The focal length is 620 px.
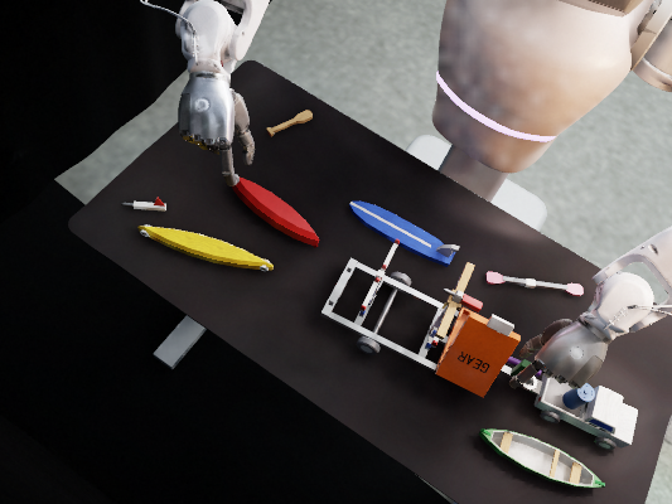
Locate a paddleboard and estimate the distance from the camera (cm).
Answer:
(395,226), 129.4 cm

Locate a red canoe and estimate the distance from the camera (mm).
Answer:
(285, 212), 1251 mm

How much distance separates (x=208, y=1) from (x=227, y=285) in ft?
1.685

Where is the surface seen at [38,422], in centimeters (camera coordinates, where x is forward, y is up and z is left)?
(173.3, -47.4, 82.5)

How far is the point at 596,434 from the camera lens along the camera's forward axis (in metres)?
1.124

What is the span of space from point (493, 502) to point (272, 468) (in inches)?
33.02

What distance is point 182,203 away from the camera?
127.0 cm

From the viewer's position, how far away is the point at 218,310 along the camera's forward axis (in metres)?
1.173

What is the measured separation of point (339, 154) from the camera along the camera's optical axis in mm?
1381

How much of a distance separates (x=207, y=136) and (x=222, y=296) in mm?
345

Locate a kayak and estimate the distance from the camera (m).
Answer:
(203, 247), 1.197 m

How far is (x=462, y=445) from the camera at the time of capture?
3.648 ft

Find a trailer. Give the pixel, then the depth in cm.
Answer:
(480, 360), 105.9 cm

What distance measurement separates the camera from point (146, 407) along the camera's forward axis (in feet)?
5.872

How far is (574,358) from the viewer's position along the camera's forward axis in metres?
0.997

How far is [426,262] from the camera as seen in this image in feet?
4.197

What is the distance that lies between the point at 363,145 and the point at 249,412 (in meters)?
0.884

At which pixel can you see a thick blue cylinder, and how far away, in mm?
(578, 396), 1088 mm

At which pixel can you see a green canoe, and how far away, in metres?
[540, 461], 1.112 metres

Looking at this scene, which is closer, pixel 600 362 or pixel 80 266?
pixel 600 362

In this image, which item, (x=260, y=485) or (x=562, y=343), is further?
(x=260, y=485)

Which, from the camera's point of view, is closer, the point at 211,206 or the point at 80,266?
the point at 211,206

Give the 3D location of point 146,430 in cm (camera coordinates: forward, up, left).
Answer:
(176.1, -50.4, 53.4)
